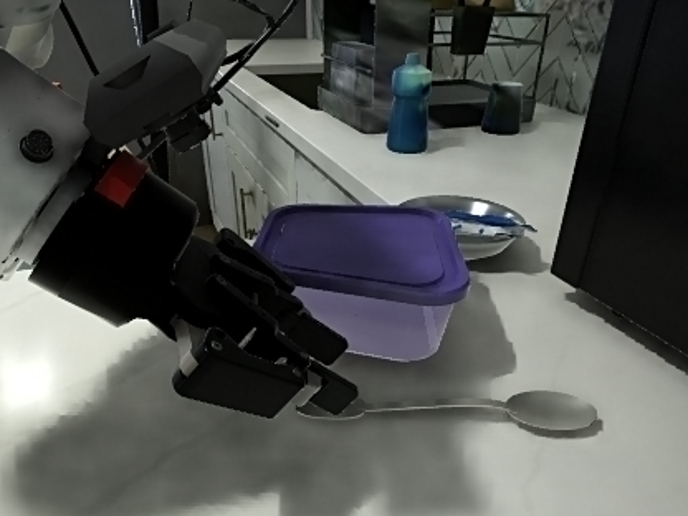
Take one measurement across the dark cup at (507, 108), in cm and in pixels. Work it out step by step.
True size: about 6.3 cm
Edge pixels: (486, 107), (520, 109)
Apparent size = sqrt((520 - 486)^2 + (109 - 107)^2) = 34 px
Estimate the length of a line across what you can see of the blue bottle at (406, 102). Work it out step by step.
True size: about 5.8 cm
Edge pixels: (392, 102), (428, 104)
Apparent size = sqrt((428 - 392)^2 + (104 - 102)^2) = 36 px
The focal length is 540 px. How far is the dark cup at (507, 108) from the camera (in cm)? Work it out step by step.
Depth = focal length * true size / apparent size = 540 * 6.3 / 34 = 100.1 cm
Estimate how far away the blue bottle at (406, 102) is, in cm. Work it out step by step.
Depth = focal length * true size / apparent size = 540 * 5.8 / 36 = 87.0 cm
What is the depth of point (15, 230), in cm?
21.4
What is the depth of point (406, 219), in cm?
46.1
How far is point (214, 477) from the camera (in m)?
0.304
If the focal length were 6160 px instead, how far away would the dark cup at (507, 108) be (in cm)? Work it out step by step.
Depth = focal length * true size / apparent size = 6160 * 6.3 / 34 = 1141.4 cm
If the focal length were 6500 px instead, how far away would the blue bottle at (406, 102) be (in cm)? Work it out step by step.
Depth = focal length * true size / apparent size = 6500 * 5.8 / 36 = 1047.2 cm
